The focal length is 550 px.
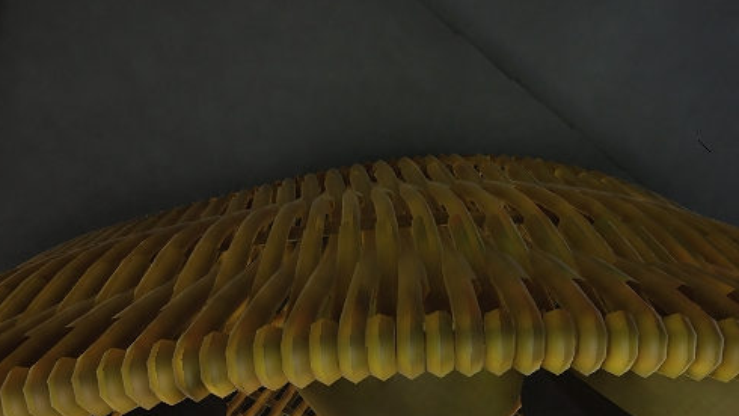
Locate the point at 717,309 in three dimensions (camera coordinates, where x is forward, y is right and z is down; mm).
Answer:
(58, 38, 11)

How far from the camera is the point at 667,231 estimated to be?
8.1cm

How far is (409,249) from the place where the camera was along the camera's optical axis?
7.7cm

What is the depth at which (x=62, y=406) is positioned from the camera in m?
0.054

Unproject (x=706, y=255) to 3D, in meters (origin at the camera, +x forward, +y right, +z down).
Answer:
(0.077, 0.048, 0.007)

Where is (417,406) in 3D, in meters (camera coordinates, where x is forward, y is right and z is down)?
(0.096, 0.008, 0.035)

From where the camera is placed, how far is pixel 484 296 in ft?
0.210

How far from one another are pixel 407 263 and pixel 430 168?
0.178 feet

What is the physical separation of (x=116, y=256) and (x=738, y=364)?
8.6cm

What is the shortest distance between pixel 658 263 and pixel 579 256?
11 mm

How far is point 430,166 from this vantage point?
4.74 inches

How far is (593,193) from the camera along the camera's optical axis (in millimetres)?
100

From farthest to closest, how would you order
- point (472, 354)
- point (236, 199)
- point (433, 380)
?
point (236, 199), point (433, 380), point (472, 354)

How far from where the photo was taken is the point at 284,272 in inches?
2.79

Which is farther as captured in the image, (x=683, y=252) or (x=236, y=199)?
(x=236, y=199)

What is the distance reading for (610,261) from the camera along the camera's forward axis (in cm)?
7.1

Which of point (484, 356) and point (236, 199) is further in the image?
point (236, 199)

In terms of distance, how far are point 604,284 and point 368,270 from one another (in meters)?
0.027

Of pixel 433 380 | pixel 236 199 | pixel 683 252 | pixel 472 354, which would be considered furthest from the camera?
pixel 236 199

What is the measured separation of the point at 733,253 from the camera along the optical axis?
0.255ft

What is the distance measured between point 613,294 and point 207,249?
5.6cm

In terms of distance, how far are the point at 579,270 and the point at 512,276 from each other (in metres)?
0.013
